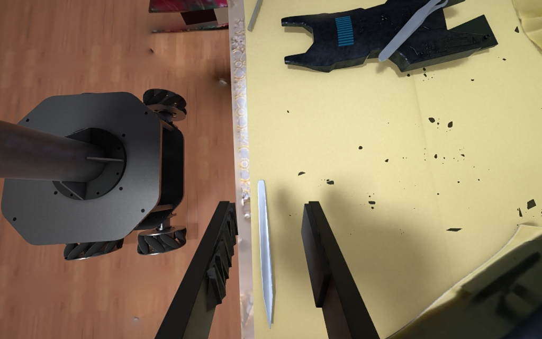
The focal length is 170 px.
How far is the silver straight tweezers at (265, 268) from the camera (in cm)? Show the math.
Actual span ≈ 15.4 cm
Edges: (260, 180), (270, 328)
Span in the image = √((270 − 260)² + (328 − 180)²) = 148 px
Depth = focal length × actual span / span in the image = 170 × 15.4 / 148 = 17.7 cm
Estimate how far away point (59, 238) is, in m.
0.542
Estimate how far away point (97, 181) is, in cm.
55.6
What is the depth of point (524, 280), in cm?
15.8
